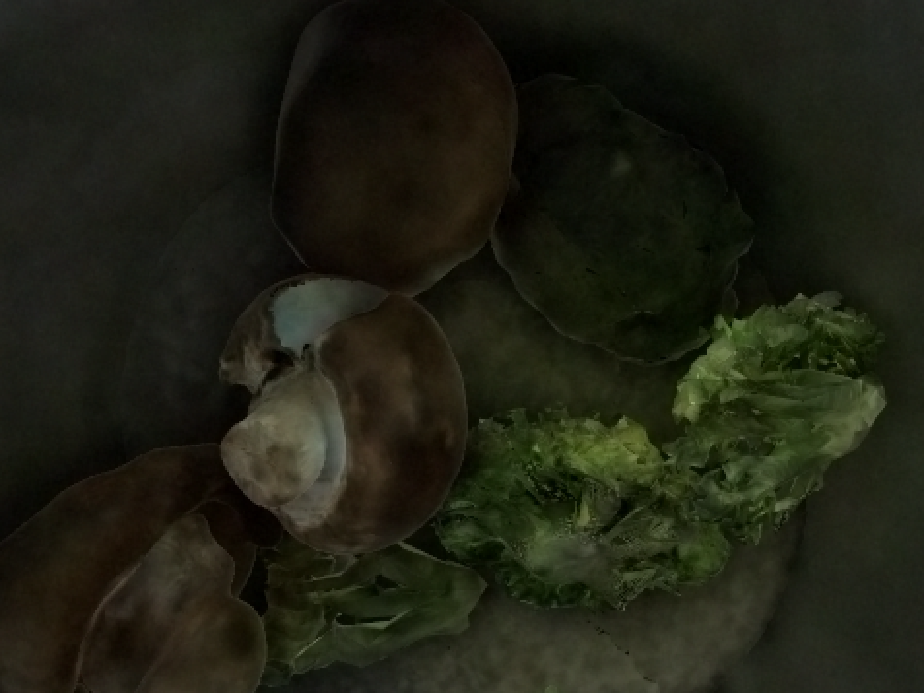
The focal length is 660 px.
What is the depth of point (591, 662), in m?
0.168
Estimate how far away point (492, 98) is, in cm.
12.0
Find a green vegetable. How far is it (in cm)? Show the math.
Position in the image: (777, 431)
Opposite edges: (706, 350), (830, 462)
Apparent size = sqrt((830 - 706)^2 + (462 - 350)^2) = 167 px
True size: about 3.3 cm
Distance from the camera = focal length * true size / apparent size = 660 * 3.3 / 167 = 13.0 cm
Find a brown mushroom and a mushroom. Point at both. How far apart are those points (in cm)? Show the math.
Brown mushroom: at (391, 398), depth: about 11.3 cm
Mushroom: at (404, 177), depth: about 11.7 cm
Gap in the image plane: about 3.9 cm
Depth gap = 11.7 - 11.3 = 0.4 cm
Total distance = sqrt(gap in the image plane^2 + depth gap^2) = sqrt(3.9^2 + 0.4^2) = 3.9 cm
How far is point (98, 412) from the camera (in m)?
0.152
